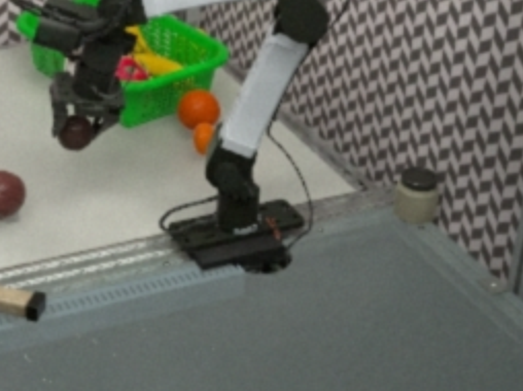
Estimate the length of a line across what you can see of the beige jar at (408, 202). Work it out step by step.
Actual size ≈ 6.2 cm
Edges: (394, 201), (436, 206)
Size in the image = √((436 - 394)² + (206 - 201)²) = 42 px
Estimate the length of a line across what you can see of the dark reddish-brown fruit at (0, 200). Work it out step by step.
Actual size ≈ 7.3 cm
Edges: (0, 171), (0, 220)
Size in the image = 220 - 171 = 49 px
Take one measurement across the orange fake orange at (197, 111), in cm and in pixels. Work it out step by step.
Actual size ≈ 7.3 cm
Edges: (177, 111), (220, 111)
Size in the image = 220 - 177 = 43 px
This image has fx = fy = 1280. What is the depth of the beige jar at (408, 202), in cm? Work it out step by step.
Distance = focal length · actual size / size in the image = 1280 · 6.2 / 42 = 189.0 cm
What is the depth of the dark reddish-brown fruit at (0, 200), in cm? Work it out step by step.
Distance = focal length · actual size / size in the image = 1280 · 7.3 / 49 = 190.7 cm
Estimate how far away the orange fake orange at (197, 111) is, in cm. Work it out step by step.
Distance = focal length · actual size / size in the image = 1280 · 7.3 / 43 = 217.3 cm
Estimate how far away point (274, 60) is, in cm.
175.9
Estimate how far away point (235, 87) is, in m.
2.362
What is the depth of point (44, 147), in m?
2.151
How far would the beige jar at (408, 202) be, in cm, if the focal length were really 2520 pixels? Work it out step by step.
Distance = focal length · actual size / size in the image = 2520 · 6.2 / 42 = 372.0 cm
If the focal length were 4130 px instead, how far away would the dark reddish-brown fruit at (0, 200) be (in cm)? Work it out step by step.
Distance = focal length · actual size / size in the image = 4130 · 7.3 / 49 = 615.3 cm
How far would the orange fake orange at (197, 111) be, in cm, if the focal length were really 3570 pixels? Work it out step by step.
Distance = focal length · actual size / size in the image = 3570 · 7.3 / 43 = 606.1 cm
